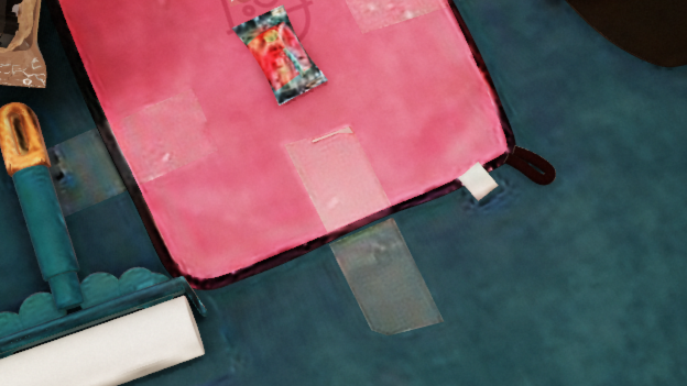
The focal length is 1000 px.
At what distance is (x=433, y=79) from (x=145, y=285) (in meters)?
0.27

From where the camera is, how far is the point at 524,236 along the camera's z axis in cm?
76.2

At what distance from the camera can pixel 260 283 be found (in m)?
0.74

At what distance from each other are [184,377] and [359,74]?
263 mm

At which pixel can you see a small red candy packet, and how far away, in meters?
[265, 46], 0.760 meters

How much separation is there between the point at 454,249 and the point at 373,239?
6.1 cm

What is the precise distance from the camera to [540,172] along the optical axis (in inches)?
30.39

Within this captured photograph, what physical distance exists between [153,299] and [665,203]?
1.297 feet

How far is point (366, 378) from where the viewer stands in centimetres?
73.5

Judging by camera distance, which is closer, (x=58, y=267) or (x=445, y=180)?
(x=58, y=267)

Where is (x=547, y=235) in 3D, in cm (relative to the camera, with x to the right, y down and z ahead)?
(15.6, 3.3, 76.3)

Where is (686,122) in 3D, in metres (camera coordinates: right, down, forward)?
(0.270, -0.056, 0.787)

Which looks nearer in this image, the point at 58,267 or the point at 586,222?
the point at 58,267

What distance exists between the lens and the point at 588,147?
778 millimetres

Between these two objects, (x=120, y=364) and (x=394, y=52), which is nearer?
(x=120, y=364)

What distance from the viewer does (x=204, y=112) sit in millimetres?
759

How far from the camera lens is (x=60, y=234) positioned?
714 mm

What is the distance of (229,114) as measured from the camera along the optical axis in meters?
0.76
